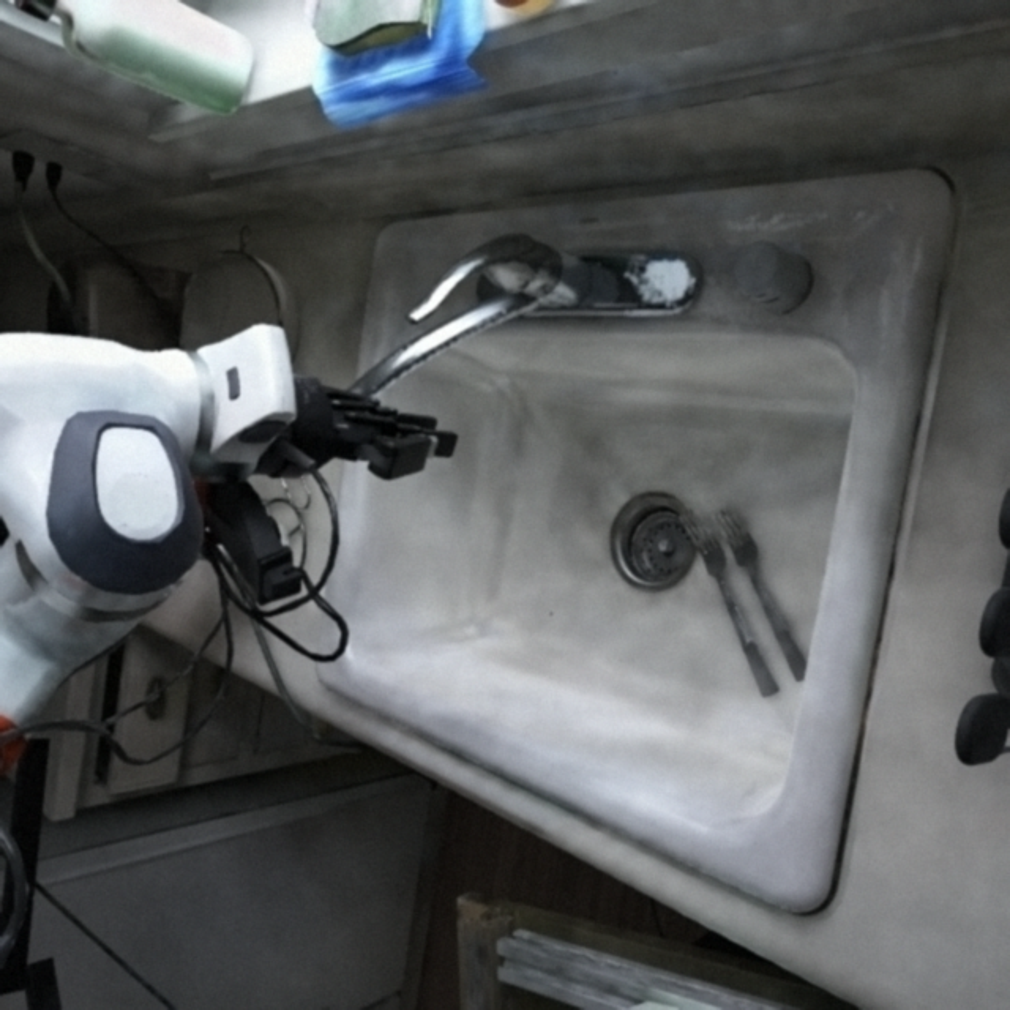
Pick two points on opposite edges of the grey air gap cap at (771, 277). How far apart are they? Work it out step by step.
True span ≈ 4.0 cm
Edges: (756, 300), (788, 252)
Apparent span = √((788 − 756)² + (300 − 252)²) = 58 px
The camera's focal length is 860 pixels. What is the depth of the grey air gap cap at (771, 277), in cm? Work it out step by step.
Depth = focal length × true span / apparent span = 860 × 4.0 / 58 = 59.3 cm
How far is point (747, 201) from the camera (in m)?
0.696
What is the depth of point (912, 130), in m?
0.622
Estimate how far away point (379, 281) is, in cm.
99.2
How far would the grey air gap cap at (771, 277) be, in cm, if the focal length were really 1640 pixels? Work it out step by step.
Depth = focal length × true span / apparent span = 1640 × 4.0 / 58 = 113.1 cm
